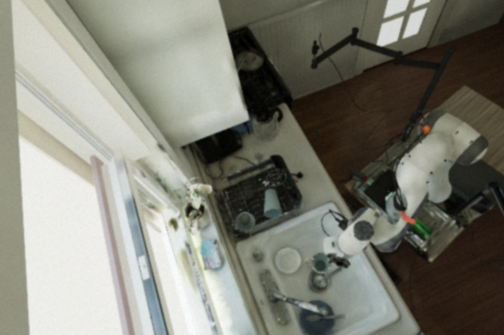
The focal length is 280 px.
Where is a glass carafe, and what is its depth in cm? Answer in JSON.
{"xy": [267, 118], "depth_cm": 154.6}
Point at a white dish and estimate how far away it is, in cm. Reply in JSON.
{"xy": [288, 257], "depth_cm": 154.5}
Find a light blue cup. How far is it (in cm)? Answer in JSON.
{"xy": [272, 205], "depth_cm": 134.4}
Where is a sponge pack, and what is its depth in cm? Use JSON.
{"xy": [212, 257], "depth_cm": 110.4}
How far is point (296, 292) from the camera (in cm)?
147.5
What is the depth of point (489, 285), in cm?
210.7
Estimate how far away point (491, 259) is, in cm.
218.3
